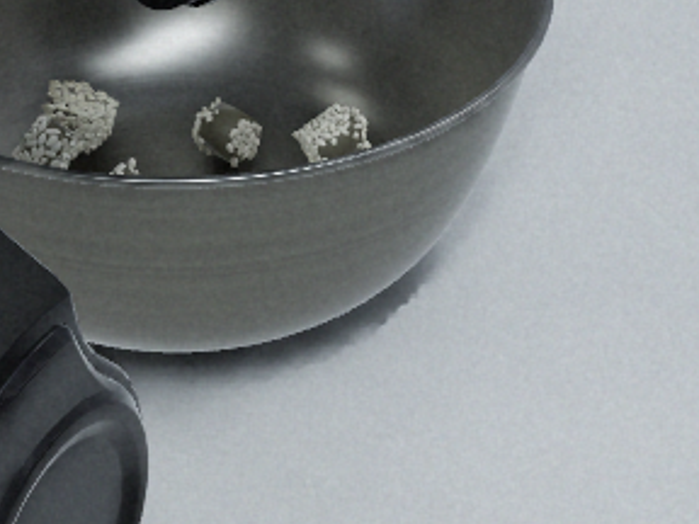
camera range to the grain-covered block near x=71, y=95: 0.781 m
camera range to the spot at x=195, y=61: 0.814 m
camera range to the spot at x=156, y=37: 0.814 m
camera range to the spot at x=404, y=401: 0.704 m
camera range to the spot at x=241, y=238: 0.642 m
